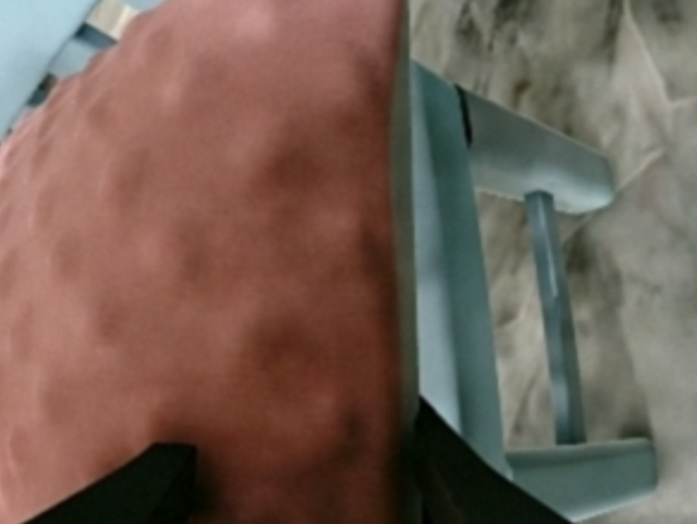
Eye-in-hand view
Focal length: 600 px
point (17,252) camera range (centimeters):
11.8
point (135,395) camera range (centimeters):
8.6
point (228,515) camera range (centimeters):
7.8
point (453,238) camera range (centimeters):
32.3
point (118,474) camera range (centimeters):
7.1
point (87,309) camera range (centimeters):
9.2
